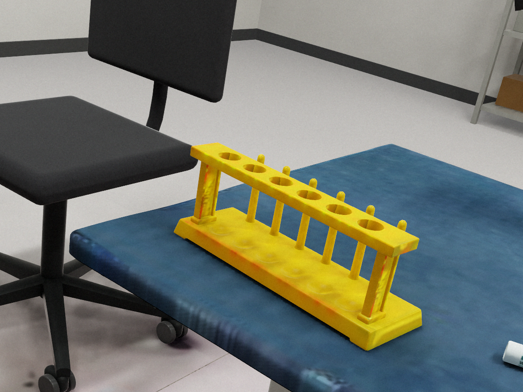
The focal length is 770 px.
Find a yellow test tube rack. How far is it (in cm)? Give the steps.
Pixel: (372, 318)
Endpoints: (272, 290), (330, 196)
Size in the image = √((330 - 272)² + (290 - 196)²) = 110 px
Actual size ≈ 9.3 cm
Depth = focal length · actual size / size in the image = 770 · 9.3 / 110 = 65.1 cm
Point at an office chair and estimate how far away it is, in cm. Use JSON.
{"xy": [10, 152], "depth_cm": 151.2}
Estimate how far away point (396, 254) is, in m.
0.561
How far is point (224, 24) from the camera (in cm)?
163.7
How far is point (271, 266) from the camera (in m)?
0.662
